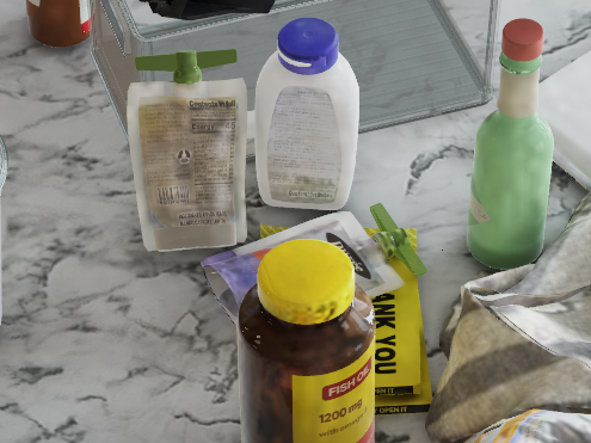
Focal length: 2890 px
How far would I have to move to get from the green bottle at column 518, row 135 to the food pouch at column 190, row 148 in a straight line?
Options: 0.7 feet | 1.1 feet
0.7 feet
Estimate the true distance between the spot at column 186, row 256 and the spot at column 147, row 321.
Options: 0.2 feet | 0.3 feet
0.2 feet
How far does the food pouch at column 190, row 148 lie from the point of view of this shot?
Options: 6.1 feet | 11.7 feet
6.1 feet
